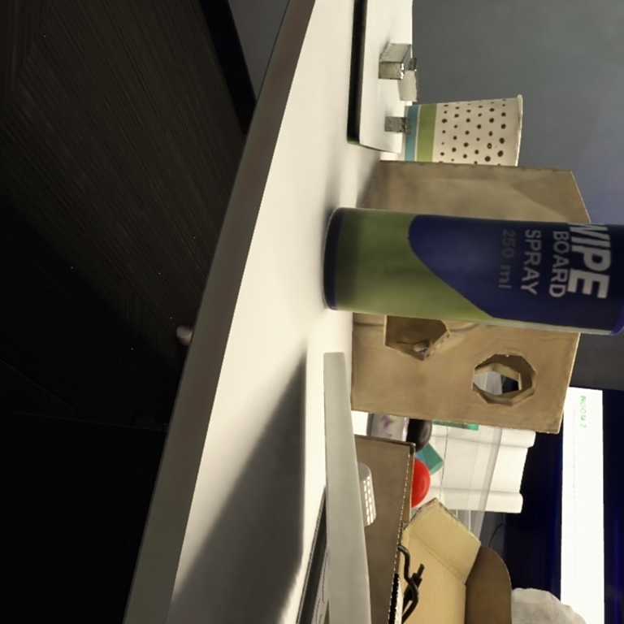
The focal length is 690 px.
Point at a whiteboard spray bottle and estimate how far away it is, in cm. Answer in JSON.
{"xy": [568, 260], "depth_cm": 29.7}
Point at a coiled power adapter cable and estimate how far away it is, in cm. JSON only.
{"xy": [413, 593], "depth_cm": 46.2}
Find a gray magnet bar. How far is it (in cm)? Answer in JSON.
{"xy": [391, 64], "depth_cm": 40.5}
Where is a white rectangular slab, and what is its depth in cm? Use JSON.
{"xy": [357, 602], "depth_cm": 16.3}
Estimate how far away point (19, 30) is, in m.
1.31
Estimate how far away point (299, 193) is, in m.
0.26
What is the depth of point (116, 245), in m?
1.77
